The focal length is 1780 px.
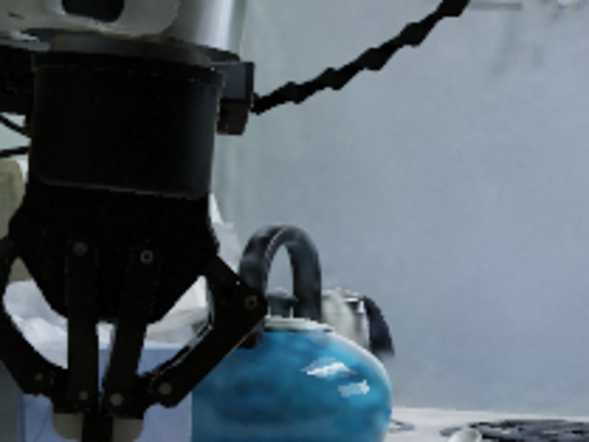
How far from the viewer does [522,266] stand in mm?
2071

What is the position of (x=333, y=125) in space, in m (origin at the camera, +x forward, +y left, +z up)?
(2.104, -0.046, 0.113)

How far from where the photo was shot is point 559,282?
2.06m

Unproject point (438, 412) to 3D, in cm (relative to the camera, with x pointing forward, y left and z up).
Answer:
(199.9, -16.2, -21.6)

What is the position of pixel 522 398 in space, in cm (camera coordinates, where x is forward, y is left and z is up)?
(206.8, -26.5, -20.6)

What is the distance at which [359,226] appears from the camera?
209.8 cm

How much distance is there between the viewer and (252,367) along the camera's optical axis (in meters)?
1.39

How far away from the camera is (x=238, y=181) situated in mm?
2118

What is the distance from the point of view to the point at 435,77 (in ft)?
6.85

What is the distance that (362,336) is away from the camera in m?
1.79

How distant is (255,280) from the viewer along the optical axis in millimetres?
1418

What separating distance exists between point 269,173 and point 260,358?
29.03 inches

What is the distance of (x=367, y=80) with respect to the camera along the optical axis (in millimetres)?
2099
